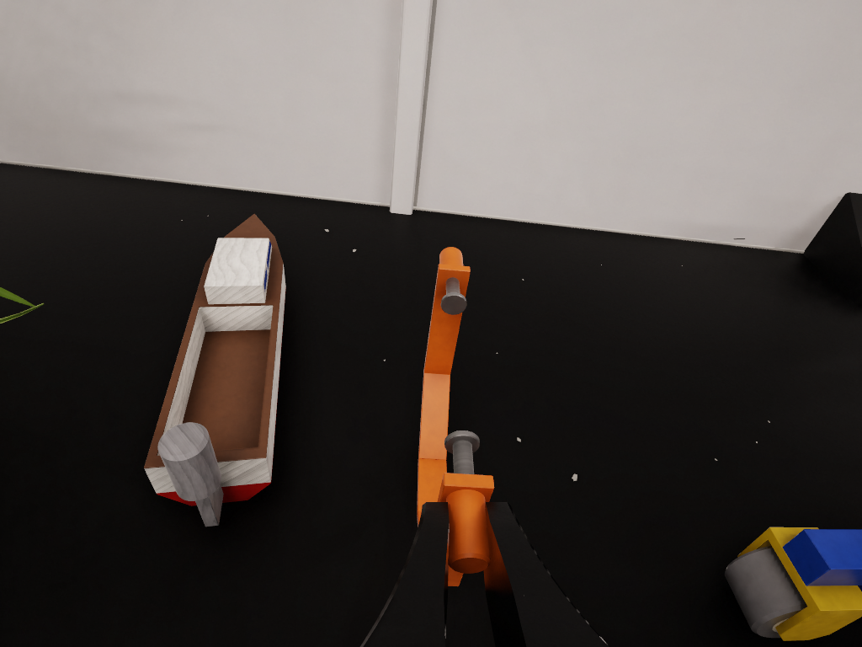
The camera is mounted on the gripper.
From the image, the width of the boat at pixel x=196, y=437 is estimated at 6 cm.
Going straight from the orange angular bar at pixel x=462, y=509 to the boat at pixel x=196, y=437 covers 12 cm.
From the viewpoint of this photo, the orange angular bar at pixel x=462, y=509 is 13 cm away.
